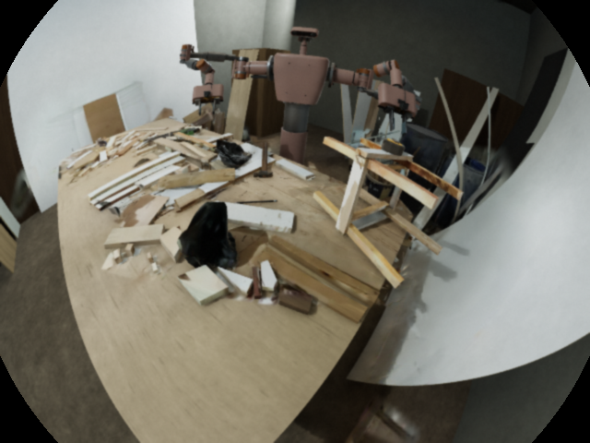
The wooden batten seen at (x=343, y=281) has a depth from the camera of 0.591 m.
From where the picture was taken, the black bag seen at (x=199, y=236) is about 0.584 m away.
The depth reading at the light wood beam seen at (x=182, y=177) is 0.878 m.
